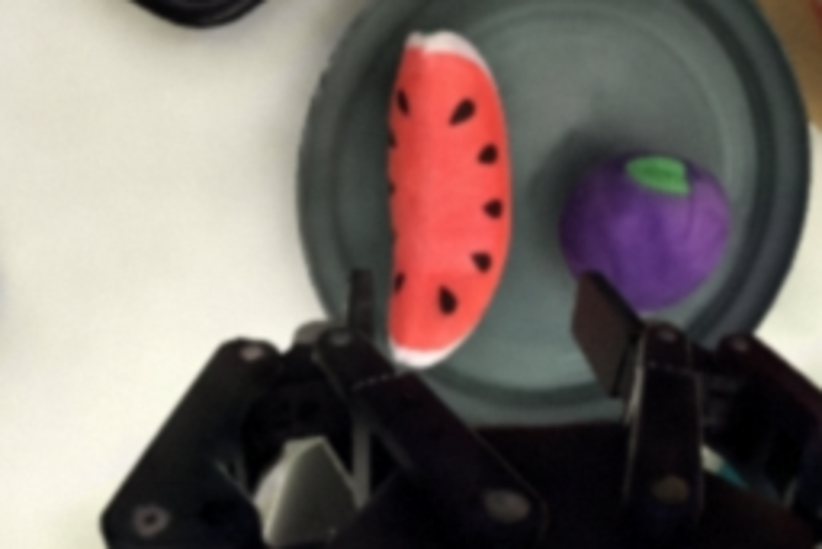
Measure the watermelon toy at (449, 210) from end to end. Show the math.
Physical span ≈ 12.8 cm
Edges: (449, 32), (449, 353)
Span in the image = 353 - 32 = 321 px
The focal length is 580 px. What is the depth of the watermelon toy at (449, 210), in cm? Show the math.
Distance from the camera = focal length × physical span / span in the image = 580 × 12.8 / 321 = 23.1 cm
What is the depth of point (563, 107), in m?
0.26
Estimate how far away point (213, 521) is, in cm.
7.6
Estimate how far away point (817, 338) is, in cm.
30.0
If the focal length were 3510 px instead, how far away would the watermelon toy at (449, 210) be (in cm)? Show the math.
Distance from the camera = focal length × physical span / span in the image = 3510 × 12.8 / 321 = 140.0 cm
